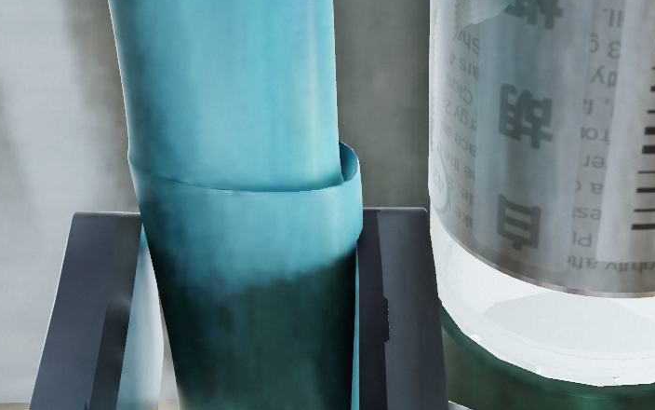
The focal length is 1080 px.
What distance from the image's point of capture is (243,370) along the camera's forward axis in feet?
0.353

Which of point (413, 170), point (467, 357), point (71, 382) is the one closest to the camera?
point (71, 382)

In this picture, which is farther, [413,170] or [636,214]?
[413,170]

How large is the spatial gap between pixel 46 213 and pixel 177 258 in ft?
0.191

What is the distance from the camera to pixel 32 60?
13.9 cm

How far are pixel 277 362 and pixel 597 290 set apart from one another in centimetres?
3.4

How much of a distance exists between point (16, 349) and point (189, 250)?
0.080m

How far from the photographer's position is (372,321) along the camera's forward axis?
0.095m

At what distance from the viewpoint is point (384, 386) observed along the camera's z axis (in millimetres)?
90

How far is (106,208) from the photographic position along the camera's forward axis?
0.504ft

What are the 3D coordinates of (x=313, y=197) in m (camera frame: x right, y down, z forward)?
(-0.001, -0.001, 0.098)

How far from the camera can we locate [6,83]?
5.57 inches

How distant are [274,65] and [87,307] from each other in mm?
27

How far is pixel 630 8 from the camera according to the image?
3.68 inches

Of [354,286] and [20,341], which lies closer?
[354,286]

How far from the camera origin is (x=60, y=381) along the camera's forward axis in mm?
90

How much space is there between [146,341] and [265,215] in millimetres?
19

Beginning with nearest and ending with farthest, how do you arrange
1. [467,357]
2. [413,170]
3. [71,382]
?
1. [71,382]
2. [467,357]
3. [413,170]

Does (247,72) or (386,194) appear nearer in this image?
(247,72)

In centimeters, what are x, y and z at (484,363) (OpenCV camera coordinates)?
(1.8, 1.8, 12.5)

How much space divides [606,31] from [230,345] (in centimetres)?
4.6

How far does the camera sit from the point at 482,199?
113 millimetres

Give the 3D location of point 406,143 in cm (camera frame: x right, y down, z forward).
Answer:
(1.1, -0.8, 14.8)
